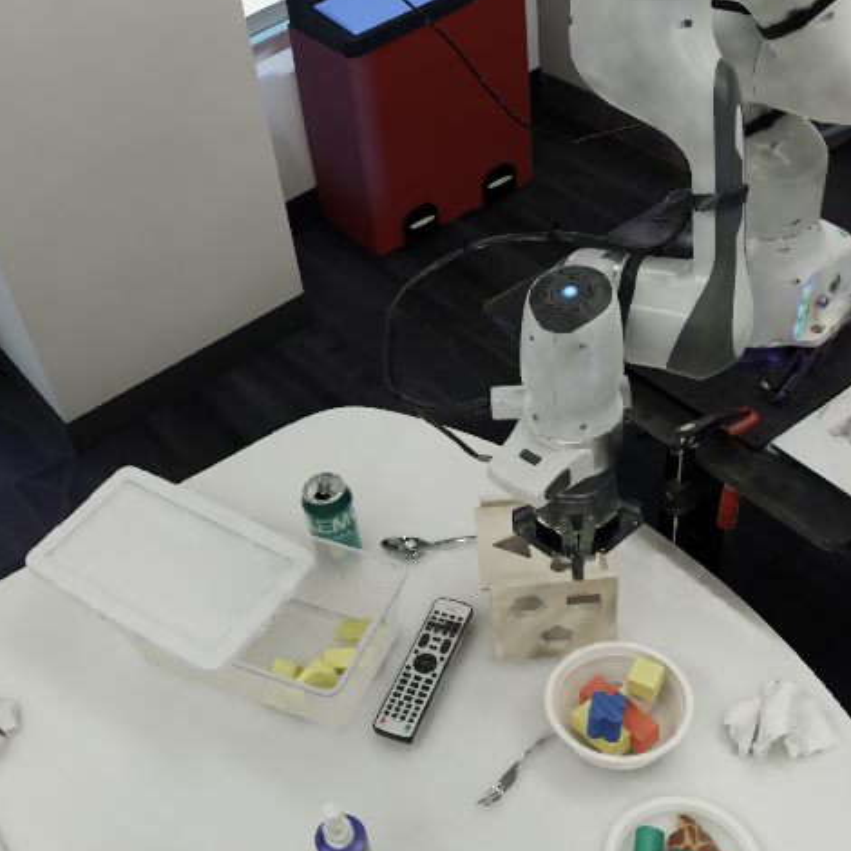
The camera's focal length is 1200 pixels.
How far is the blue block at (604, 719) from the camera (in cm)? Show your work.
True span ~ 4.8 cm
Opposite edges: (602, 738), (609, 695)
Span in pixels = sqrt((609 - 602)**2 + (738 - 695)**2) = 44 px
Distance = focal length * true span / span in pixels = 1200 * 4.8 / 44 = 130.9 cm
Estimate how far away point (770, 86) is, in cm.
120.8
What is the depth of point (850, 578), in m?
2.307
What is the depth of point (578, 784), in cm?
129.1
